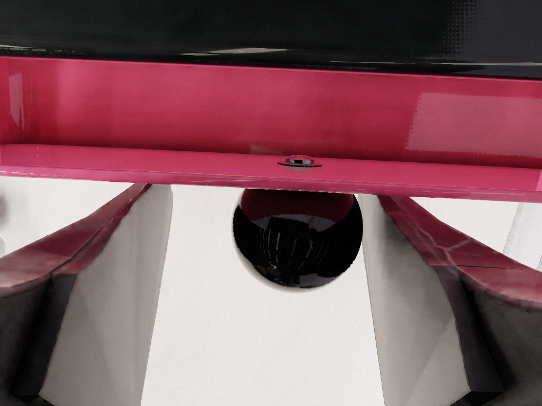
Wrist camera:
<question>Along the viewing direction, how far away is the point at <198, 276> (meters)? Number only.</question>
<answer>0.294</answer>
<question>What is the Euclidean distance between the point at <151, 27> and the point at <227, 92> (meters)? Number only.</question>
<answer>0.055</answer>
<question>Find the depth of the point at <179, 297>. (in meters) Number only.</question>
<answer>0.296</answer>
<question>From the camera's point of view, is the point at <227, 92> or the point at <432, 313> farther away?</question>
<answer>point at <227, 92></answer>
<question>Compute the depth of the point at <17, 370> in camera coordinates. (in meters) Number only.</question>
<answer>0.072</answer>
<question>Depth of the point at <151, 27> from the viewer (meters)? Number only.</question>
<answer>0.090</answer>
